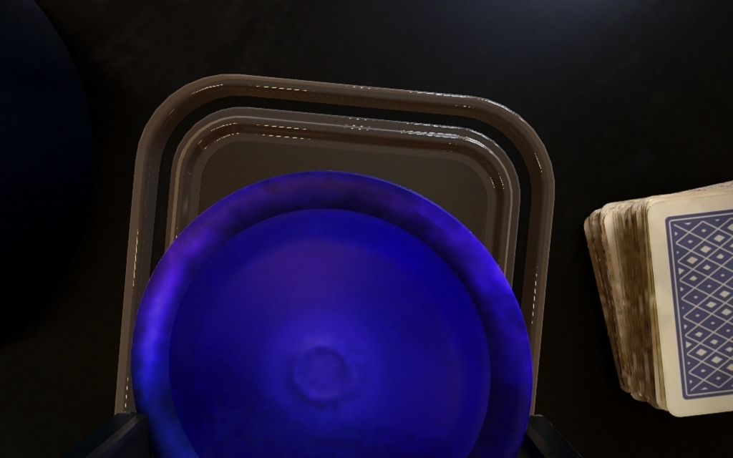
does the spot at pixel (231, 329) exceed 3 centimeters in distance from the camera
Yes.
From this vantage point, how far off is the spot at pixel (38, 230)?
About 8.2 centimeters.
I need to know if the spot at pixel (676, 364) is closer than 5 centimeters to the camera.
No.
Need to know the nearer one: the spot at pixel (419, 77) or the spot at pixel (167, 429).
The spot at pixel (167, 429).
